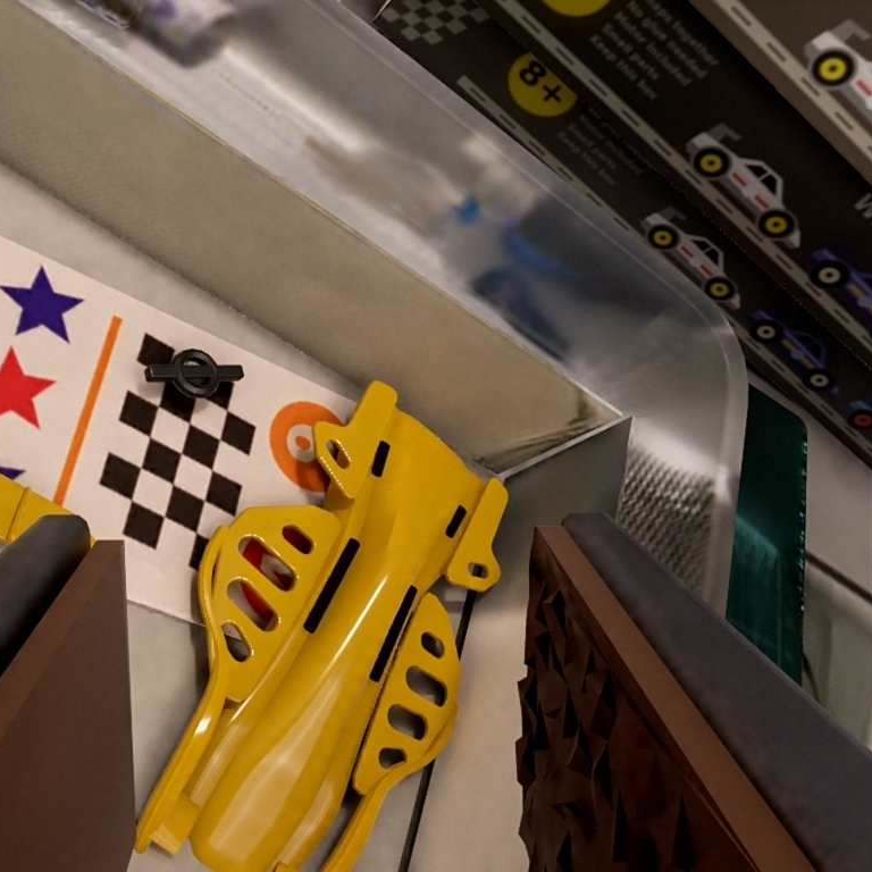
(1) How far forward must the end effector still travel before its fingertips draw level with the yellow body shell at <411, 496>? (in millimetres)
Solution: 152 millimetres.
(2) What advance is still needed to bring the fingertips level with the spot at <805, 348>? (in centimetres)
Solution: Still 26.9 centimetres.
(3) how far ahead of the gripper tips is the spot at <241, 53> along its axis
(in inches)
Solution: About 7.9 inches.
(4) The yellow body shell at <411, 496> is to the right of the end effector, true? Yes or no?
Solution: Yes.
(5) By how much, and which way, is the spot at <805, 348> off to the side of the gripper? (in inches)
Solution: Looks like 5.9 inches to the right.
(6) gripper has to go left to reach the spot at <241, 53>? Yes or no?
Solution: Yes.
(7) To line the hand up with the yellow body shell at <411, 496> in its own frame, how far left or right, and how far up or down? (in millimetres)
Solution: Shift 18 millimetres to the right and 25 millimetres down.
